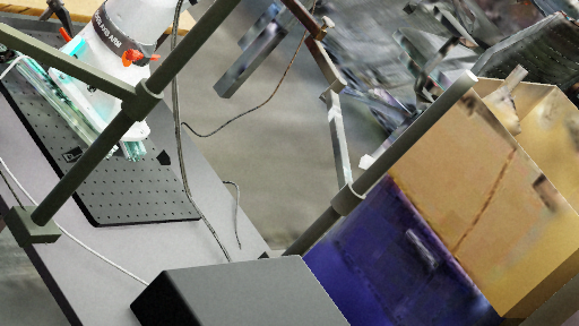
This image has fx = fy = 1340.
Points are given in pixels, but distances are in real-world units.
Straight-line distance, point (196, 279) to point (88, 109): 0.4 m.
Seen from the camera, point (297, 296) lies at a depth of 2.3 m.
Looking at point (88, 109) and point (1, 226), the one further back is point (1, 226).
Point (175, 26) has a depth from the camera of 2.3 m.
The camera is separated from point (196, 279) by 2.1 m.
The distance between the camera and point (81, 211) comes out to 2.2 m.
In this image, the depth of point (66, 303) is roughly 2.0 m.
